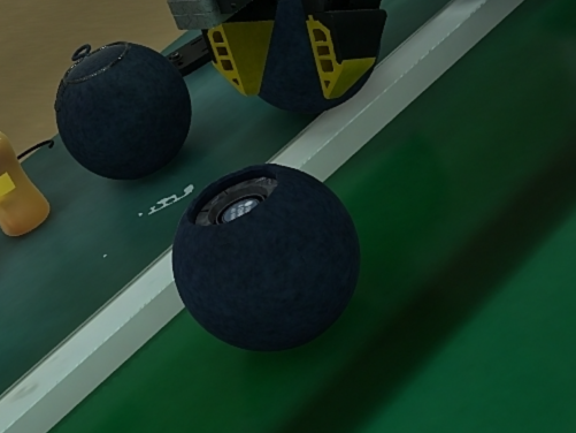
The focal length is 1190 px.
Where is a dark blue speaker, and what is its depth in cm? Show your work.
Position in the image: (104, 111)
Endpoints: (56, 94), (189, 127)
Size in the image = √((189 - 56)² + (127 - 94)²) = 137 px
Actual size ≈ 12.9 cm
Depth = focal length · actual size / size in the image = 1190 · 12.9 / 137 = 112.1 cm
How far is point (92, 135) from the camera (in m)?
1.094
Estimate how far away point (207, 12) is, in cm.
82.5
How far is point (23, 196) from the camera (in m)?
1.159
